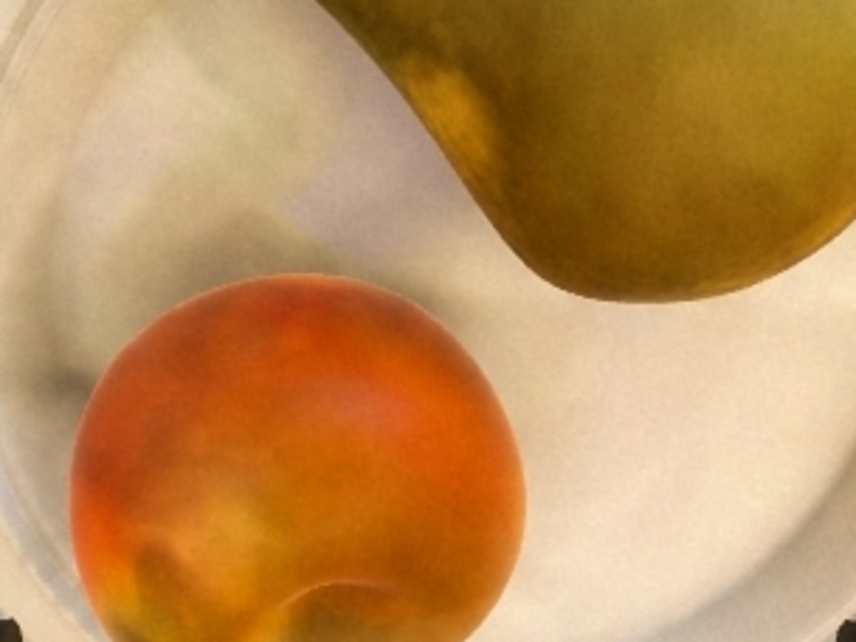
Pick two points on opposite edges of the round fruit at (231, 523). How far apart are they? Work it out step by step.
True size: about 6.8 cm
Edges: (87, 596), (495, 392)
Size in the image = sqrt((495 - 87)^2 + (596 - 392)^2) = 456 px
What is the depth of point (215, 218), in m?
0.204
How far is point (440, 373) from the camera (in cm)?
16.1
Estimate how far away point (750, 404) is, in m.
0.219
